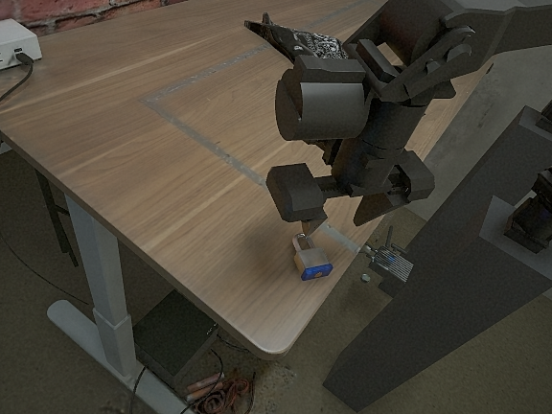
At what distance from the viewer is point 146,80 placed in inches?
28.71

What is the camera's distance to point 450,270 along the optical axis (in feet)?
2.40

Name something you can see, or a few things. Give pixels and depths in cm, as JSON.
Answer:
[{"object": "padlock", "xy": [318, 265], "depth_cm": 50.9}, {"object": "black case", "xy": [166, 339], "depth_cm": 115.2}, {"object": "white power outlet box", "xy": [2, 40], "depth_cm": 62.9}]

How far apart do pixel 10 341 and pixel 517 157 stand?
157.8 cm

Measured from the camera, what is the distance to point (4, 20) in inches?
26.38

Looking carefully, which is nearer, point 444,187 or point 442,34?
point 442,34

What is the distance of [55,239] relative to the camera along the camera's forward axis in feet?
4.64

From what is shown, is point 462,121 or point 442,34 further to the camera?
point 462,121

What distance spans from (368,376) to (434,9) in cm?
105.7

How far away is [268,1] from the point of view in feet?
3.70

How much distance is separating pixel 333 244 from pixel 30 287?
1.18m

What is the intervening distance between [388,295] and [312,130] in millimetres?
1441

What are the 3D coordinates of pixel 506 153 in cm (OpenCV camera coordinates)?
(63.1, -14.6, 103.6)

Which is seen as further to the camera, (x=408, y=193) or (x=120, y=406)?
(x=120, y=406)

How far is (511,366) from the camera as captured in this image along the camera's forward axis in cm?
150.9

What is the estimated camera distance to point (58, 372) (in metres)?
1.14

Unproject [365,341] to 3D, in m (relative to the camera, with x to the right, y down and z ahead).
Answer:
(0.246, 0.370, 1.036)

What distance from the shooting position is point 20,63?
2.194 ft
